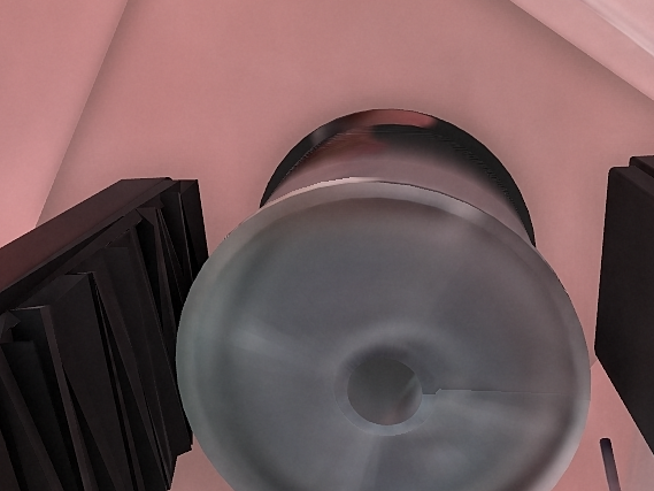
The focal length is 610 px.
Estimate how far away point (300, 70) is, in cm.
9.5
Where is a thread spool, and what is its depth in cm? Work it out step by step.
Location: (454, 388)
Opposite edges: (192, 430), (548, 264)
Span in pixels = √((548 − 192)² + (430 − 264)²) = 393 px
True span ≈ 4.5 cm
Depth = focal length × true span ÷ span in pixels = 610 × 4.5 ÷ 393 = 7.0 cm
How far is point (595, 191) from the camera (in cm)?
10.1
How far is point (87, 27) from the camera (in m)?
0.084
